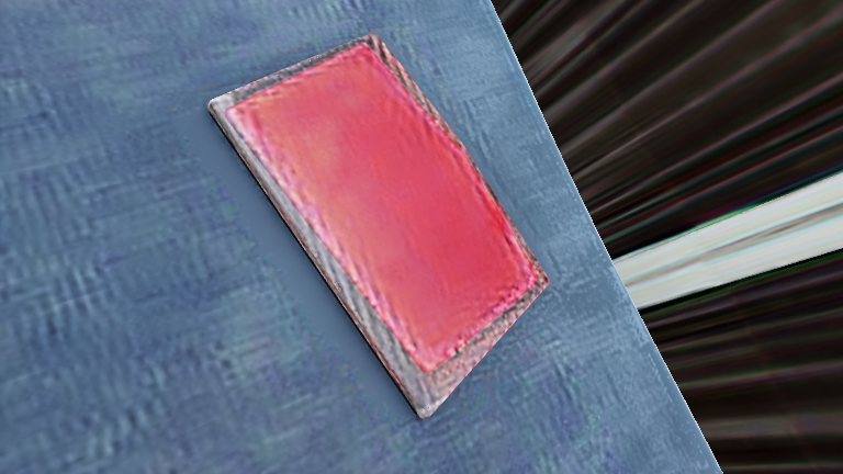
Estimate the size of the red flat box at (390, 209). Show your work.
Actual span: about 12.2 cm
Edge pixels: (292, 65), (488, 351)
Apparent span = sqrt((488 - 292)^2 + (351 - 65)^2) = 347 px
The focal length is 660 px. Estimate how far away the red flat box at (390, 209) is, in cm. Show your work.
Distance from the camera = focal length * actual span / apparent span = 660 * 12.2 / 347 = 23.2 cm
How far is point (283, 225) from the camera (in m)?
0.22
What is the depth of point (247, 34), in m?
0.23
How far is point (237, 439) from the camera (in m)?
0.19
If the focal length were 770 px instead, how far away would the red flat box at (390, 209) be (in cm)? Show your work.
Distance from the camera = focal length * actual span / apparent span = 770 * 12.2 / 347 = 27.1 cm
